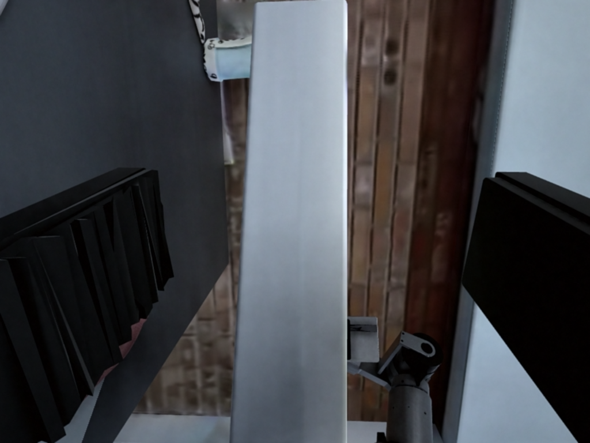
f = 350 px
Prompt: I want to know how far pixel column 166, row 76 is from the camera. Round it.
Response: ~0.57m

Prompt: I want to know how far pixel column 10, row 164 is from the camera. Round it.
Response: ~0.28m

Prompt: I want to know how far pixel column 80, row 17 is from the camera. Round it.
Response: ~0.36m

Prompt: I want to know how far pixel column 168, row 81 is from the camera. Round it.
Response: ~0.58m

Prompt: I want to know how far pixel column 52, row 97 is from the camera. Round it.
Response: ~0.32m

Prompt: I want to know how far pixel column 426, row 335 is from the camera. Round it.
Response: ~0.73m

